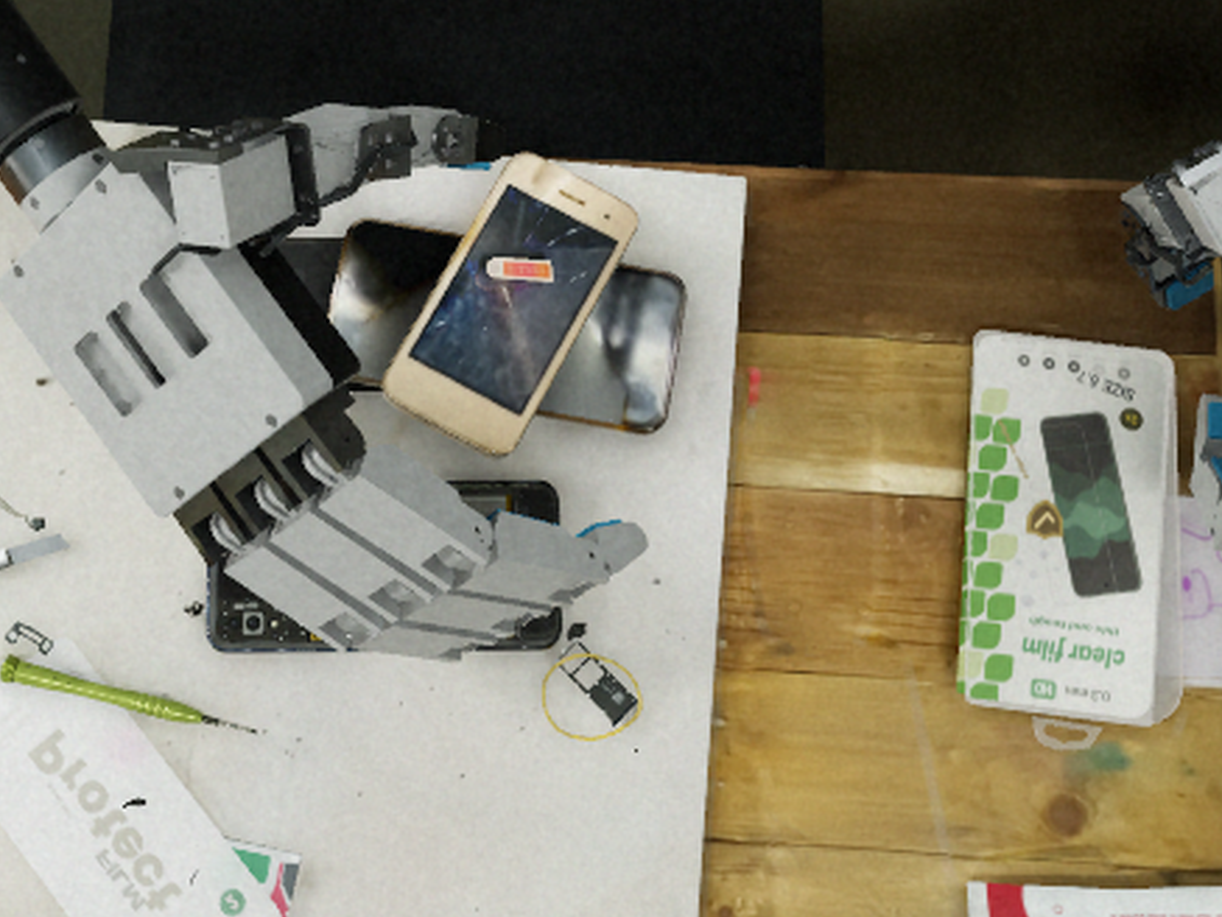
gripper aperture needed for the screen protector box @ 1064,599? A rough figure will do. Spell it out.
Ten centimetres
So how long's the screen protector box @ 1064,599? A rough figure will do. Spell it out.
Seventeen centimetres
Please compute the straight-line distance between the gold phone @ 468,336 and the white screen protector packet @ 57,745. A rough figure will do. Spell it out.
Twenty-six centimetres
